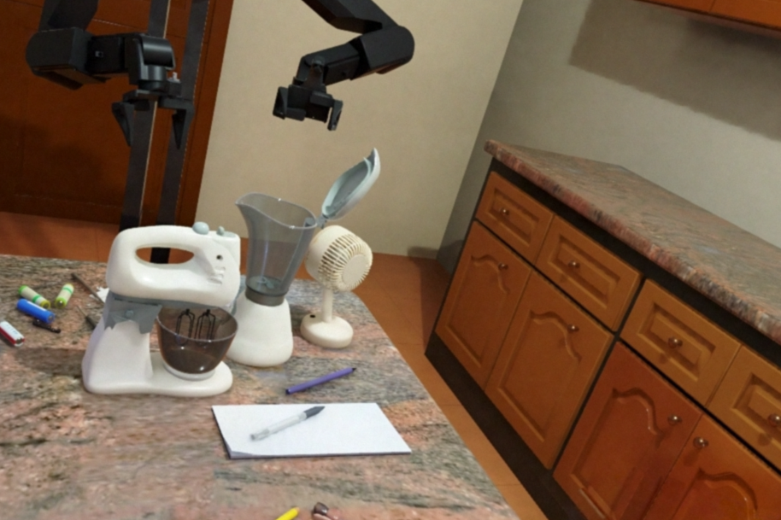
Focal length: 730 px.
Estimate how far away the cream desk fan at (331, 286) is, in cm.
104.3
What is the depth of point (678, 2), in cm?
225.8
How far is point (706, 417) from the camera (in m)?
1.764
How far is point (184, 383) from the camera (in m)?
0.864
